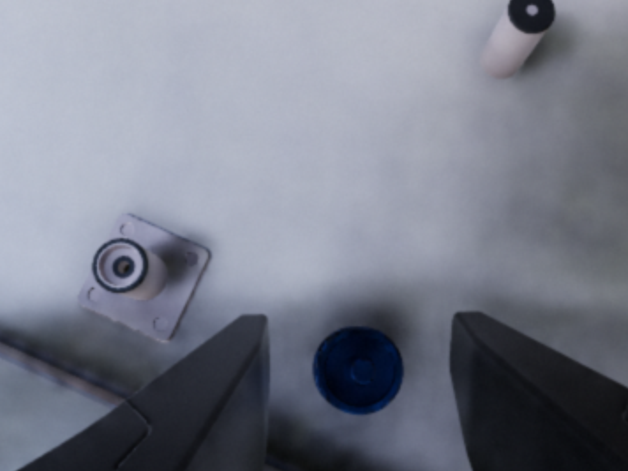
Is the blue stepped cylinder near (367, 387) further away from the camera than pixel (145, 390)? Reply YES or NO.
YES

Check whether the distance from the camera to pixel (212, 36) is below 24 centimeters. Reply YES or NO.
YES

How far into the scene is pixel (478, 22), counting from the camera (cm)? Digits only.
13.1

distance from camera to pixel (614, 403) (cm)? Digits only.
7.0

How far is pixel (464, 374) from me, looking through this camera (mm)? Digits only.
98

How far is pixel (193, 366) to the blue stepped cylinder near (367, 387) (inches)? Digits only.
1.3

